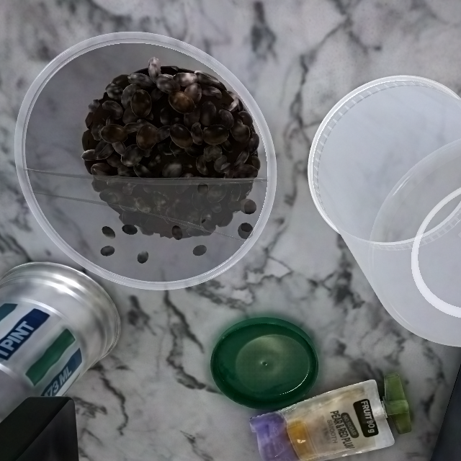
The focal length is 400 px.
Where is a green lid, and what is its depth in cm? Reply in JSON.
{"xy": [279, 379], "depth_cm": 33.7}
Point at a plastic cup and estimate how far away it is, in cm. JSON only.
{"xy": [161, 205], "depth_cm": 16.1}
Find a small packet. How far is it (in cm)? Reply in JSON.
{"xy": [343, 408], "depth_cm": 32.6}
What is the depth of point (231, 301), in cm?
31.3
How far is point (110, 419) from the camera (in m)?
0.356
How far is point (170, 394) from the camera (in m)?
0.346
